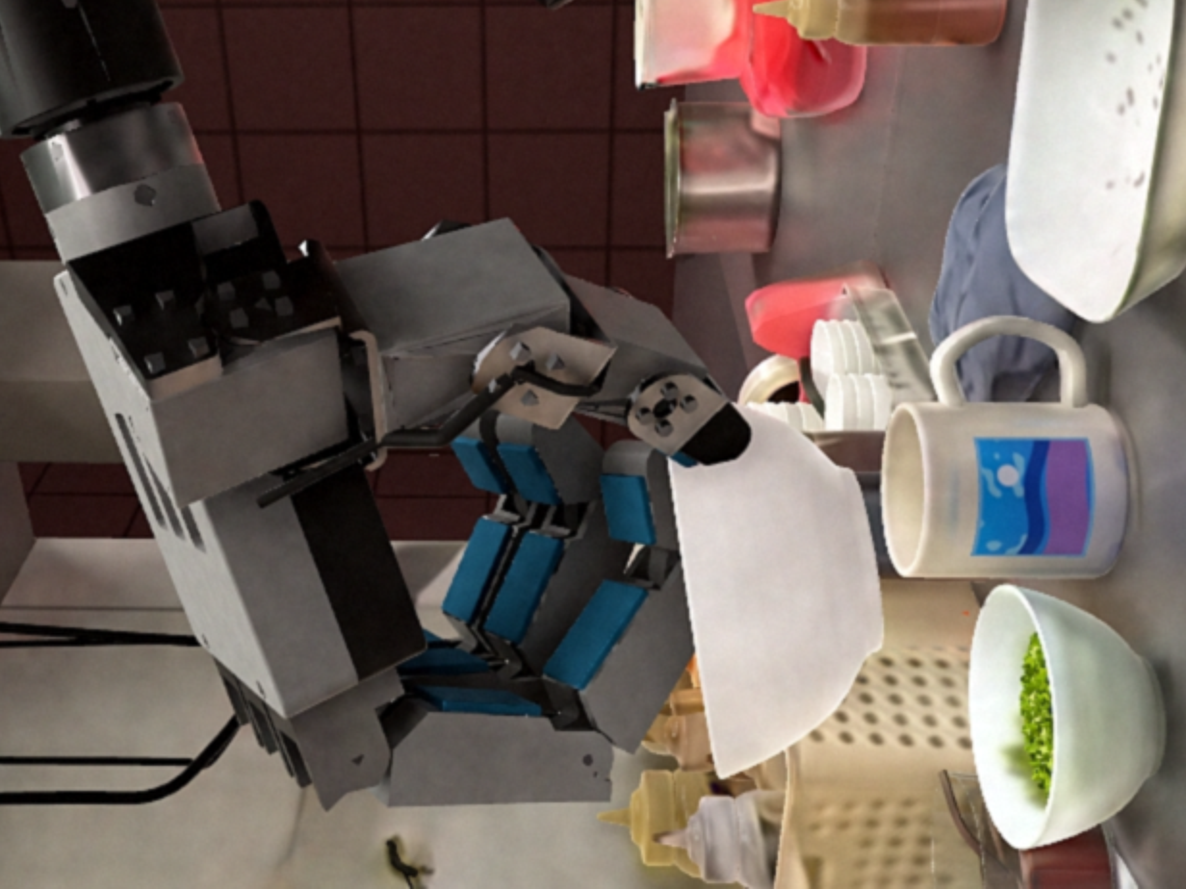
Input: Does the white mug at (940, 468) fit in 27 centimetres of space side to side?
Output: yes
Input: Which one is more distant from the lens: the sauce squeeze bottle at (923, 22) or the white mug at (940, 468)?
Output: sauce squeeze bottle
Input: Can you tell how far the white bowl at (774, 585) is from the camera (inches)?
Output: 13.1
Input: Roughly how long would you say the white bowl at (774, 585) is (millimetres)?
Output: 85
